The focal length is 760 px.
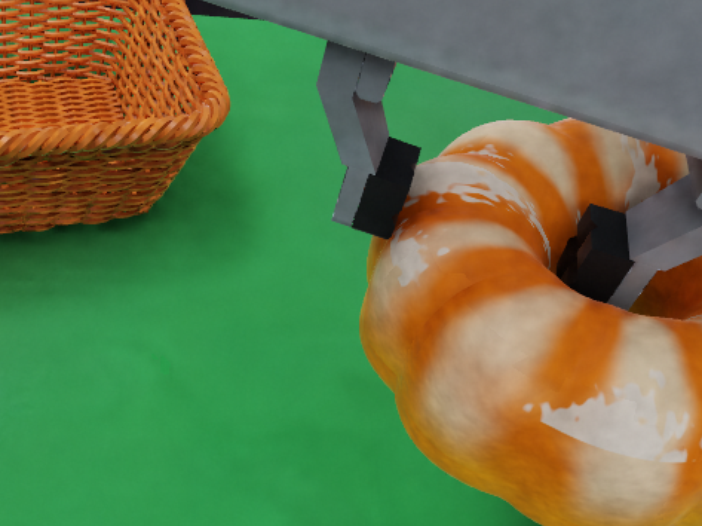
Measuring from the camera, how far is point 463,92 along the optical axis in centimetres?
59.6

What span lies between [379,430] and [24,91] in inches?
12.80

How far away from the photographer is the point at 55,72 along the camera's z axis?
504mm

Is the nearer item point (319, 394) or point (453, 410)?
point (453, 410)

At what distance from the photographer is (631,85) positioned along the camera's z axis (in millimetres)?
135

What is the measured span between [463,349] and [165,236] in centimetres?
30.8

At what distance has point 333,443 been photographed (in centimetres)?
35.0

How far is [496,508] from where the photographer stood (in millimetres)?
348

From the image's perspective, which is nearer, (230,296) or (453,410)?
(453,410)

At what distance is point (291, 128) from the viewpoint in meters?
0.524

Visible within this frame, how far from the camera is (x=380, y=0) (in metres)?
0.135

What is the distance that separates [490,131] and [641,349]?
6.9cm

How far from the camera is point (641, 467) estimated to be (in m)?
0.144

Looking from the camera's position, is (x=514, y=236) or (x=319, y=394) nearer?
(x=514, y=236)

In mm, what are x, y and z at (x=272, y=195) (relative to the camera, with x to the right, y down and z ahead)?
(-50, -42, 473)

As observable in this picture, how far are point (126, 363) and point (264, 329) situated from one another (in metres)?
0.075

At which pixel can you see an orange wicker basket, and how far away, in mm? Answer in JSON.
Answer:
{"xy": [14, 144], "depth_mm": 328}

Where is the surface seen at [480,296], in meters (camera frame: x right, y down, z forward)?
(0.025, 0.007, 0.155)
